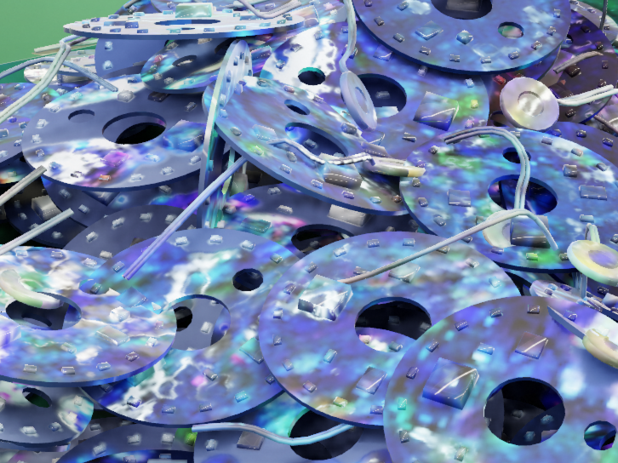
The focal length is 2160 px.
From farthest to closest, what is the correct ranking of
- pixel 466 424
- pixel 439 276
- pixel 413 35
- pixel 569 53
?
pixel 569 53 → pixel 413 35 → pixel 439 276 → pixel 466 424

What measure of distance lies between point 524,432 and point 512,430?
25 mm

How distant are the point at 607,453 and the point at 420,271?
2.46 inches

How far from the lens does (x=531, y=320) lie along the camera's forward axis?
0.429 meters

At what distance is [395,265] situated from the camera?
44.1 cm

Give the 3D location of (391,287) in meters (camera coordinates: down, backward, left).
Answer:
(0.012, -0.446, -0.017)

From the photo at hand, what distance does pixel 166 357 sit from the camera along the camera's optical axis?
441mm

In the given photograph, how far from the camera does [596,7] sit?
70.8cm

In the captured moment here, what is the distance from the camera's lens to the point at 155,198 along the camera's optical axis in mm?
546

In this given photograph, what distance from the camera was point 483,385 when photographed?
0.421m

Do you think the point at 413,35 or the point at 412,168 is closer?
the point at 412,168

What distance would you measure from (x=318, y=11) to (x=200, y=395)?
0.148 meters

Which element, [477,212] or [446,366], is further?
[477,212]

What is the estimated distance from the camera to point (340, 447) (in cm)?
44.9

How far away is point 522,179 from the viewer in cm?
47.3

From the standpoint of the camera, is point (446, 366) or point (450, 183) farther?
point (450, 183)

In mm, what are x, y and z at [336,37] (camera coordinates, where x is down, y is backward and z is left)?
(-47, -522, -7)

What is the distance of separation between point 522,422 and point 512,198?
51 millimetres

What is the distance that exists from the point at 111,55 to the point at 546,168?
167 mm

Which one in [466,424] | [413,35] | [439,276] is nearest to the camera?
[466,424]

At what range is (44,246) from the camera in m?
0.586

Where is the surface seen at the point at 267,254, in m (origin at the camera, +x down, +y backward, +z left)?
(0.005, -0.459, 0.009)

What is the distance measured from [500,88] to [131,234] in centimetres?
9.8
